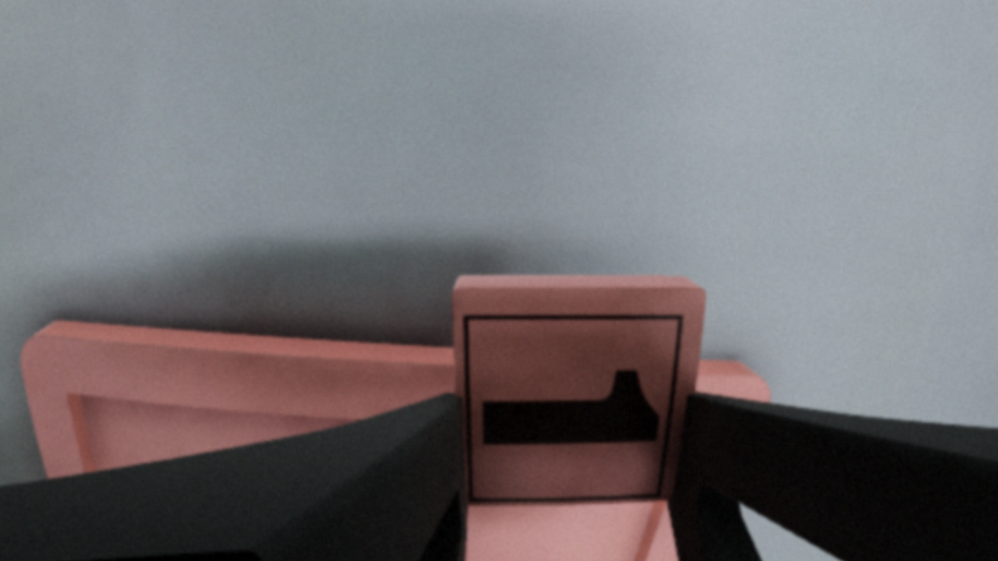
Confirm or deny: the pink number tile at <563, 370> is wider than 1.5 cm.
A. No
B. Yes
B

